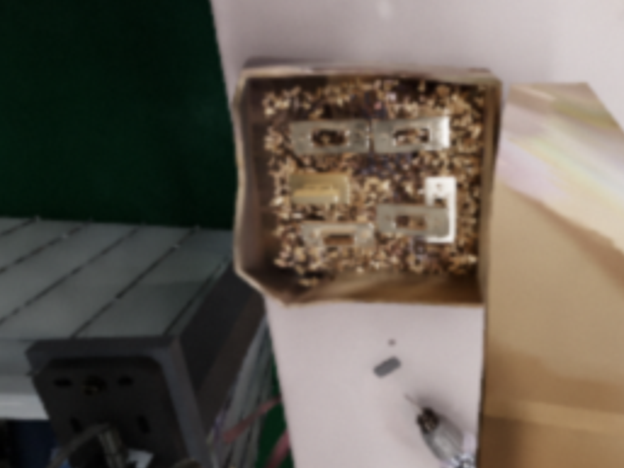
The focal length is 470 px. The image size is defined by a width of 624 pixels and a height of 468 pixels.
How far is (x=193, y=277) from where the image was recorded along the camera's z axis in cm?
94.3

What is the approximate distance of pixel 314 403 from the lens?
335 mm

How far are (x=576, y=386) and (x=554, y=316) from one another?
1.1 cm

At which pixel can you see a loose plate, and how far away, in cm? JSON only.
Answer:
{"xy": [355, 141], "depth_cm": 23.0}

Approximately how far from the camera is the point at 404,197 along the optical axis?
0.824 feet

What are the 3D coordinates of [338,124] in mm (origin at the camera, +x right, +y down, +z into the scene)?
(18, -54, 231)

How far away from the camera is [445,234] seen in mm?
236

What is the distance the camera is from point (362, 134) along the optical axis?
23.1 centimetres

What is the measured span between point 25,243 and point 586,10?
113.8cm

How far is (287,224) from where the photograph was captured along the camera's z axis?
273 millimetres

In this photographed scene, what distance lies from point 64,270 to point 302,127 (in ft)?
2.844

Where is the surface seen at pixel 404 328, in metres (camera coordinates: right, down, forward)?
(0.064, 0.059, 0.294)

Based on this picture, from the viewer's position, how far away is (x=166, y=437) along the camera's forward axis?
1.088 ft

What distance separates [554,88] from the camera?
6.52 inches

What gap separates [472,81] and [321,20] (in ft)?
0.261
